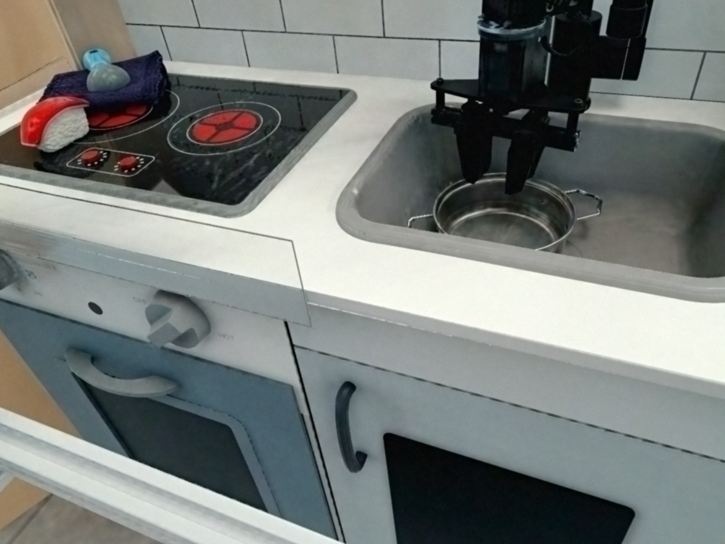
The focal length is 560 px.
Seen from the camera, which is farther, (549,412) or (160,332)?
(160,332)

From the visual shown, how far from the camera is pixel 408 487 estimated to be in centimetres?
41.2

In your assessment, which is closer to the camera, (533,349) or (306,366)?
(533,349)

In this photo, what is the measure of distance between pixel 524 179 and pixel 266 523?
261 mm

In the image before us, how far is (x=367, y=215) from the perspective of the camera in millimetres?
374

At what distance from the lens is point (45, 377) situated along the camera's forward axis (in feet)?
1.874

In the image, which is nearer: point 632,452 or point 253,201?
point 632,452

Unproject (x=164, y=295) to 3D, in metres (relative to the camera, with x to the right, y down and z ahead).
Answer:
(-0.131, 0.015, 0.370)

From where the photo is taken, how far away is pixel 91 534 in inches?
36.20

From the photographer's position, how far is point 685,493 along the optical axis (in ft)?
0.971

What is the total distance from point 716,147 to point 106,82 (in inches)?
19.13

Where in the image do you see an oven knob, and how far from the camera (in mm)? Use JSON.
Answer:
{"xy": [186, 319], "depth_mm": 365}

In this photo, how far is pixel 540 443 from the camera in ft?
1.047

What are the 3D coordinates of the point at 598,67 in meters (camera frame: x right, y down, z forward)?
(0.167, -0.145, 0.394)

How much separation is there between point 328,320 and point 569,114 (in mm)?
188

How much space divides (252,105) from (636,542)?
430 millimetres

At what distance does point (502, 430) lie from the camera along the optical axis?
0.326 metres

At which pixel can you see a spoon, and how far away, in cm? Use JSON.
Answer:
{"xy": [94, 59], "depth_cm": 52.9}

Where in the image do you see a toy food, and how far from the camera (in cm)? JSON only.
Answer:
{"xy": [40, 131], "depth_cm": 42.9}

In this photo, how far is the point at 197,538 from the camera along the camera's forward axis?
0.687 feet
